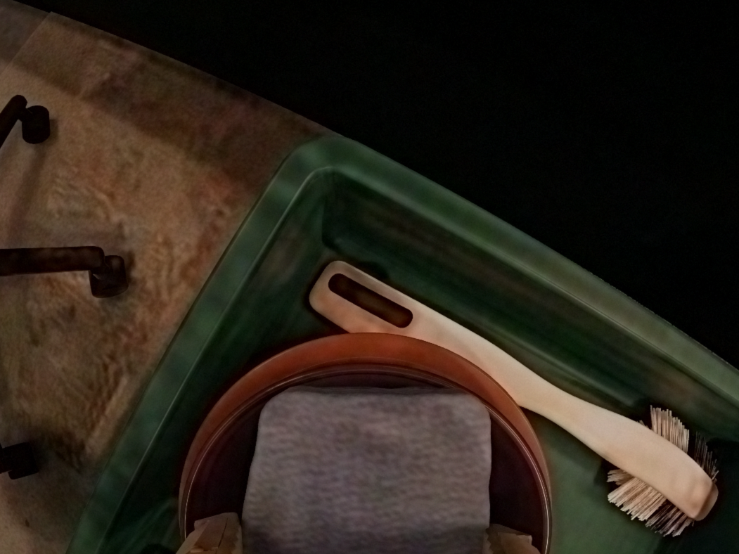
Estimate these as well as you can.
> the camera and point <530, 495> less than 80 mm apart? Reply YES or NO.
NO
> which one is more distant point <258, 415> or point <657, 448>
point <657, 448>
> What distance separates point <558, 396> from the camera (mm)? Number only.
215
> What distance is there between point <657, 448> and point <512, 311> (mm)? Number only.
113
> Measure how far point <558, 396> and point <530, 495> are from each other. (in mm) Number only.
67
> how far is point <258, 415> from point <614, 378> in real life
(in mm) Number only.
194
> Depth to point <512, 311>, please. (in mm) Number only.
231
